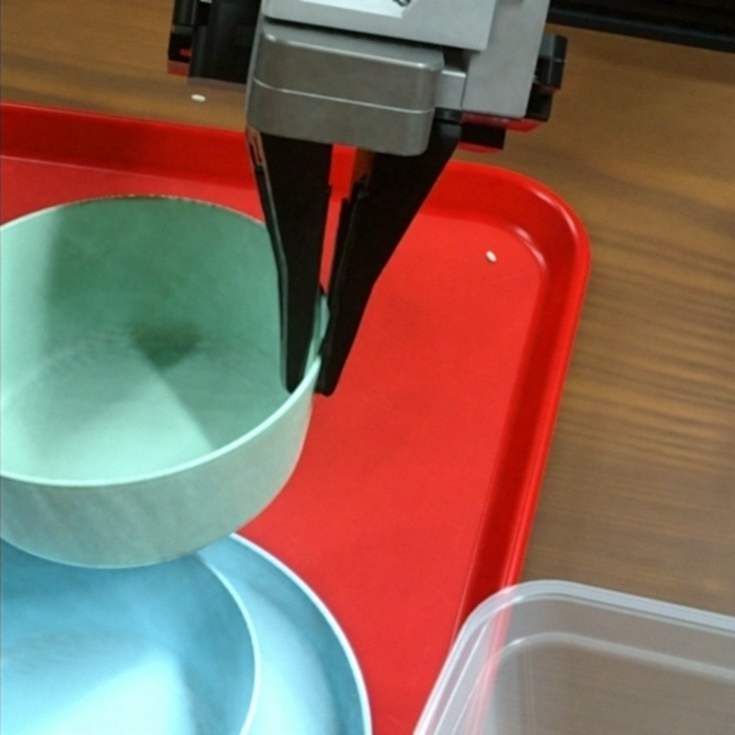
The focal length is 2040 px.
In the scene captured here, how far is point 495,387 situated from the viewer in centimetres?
70.8

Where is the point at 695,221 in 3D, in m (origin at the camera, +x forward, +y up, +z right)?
(0.776, 0.055, 0.125)

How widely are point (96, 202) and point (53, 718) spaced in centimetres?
15.3

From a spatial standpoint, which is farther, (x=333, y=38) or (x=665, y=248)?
(x=665, y=248)

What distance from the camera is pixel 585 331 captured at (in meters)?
0.734

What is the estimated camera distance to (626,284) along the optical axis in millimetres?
751

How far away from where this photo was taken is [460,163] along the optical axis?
0.771 meters

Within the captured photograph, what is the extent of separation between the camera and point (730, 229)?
772 millimetres

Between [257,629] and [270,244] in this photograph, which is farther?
[257,629]

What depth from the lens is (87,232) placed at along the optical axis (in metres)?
0.603

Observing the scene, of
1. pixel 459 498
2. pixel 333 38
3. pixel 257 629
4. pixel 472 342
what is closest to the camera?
pixel 333 38

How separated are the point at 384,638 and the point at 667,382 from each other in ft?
0.498

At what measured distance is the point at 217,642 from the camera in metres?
0.593

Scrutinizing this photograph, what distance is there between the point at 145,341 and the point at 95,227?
4.0 centimetres

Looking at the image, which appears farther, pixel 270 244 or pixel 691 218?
pixel 691 218

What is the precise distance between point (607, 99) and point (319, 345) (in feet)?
1.032

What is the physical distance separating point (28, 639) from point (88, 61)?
31.7cm

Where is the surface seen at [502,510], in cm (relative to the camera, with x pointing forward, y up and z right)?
(65.9, -4.6, 4.3)

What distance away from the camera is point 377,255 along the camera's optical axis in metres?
0.531

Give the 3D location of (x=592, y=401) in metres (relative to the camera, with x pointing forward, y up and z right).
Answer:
(0.709, -0.012, 0.078)

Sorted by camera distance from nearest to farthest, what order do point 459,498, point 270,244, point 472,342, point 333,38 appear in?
1. point 333,38
2. point 270,244
3. point 459,498
4. point 472,342

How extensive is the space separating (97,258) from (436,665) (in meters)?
0.161

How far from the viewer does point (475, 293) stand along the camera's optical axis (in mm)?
742
